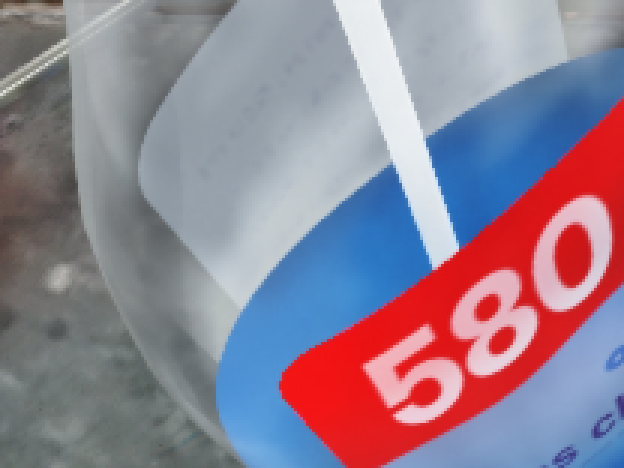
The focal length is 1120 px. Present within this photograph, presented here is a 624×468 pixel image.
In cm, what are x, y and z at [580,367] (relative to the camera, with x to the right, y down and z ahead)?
(3.3, 1.7, 14.5)

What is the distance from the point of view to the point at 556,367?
142 mm

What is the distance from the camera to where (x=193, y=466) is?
24.3cm

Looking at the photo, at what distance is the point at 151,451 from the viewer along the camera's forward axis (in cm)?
24.8

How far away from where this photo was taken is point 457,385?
0.134 metres

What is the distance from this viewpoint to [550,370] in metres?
0.142

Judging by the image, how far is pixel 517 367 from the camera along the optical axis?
137 mm

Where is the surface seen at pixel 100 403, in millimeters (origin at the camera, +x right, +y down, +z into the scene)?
(-50, 40, 258)

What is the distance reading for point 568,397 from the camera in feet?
0.489

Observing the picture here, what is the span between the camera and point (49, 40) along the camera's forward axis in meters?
0.326

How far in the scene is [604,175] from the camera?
0.383 ft
